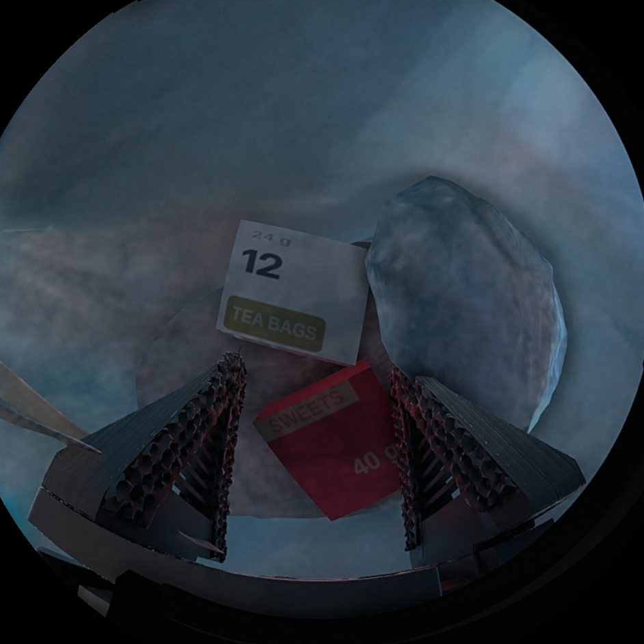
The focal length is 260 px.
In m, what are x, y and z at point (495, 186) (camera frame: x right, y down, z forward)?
(0.070, -0.055, 0.077)

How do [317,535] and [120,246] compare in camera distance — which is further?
[317,535]

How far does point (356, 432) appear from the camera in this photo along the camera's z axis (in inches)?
3.84

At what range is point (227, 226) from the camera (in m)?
0.111

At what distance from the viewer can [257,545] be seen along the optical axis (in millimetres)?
135

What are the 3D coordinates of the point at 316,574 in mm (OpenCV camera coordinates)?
(-4, 138, 93)

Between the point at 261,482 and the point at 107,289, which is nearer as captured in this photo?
the point at 107,289

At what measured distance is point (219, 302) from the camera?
0.412ft

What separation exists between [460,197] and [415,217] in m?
0.024

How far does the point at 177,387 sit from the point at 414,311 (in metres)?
0.129

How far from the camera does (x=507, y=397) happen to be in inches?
2.75

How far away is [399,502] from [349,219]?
0.203 meters

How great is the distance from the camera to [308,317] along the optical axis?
3.61 inches

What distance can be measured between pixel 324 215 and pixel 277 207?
34mm

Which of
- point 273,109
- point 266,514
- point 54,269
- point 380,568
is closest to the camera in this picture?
point 273,109

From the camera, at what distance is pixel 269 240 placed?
9.5 cm

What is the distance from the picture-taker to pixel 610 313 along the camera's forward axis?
0.188 ft
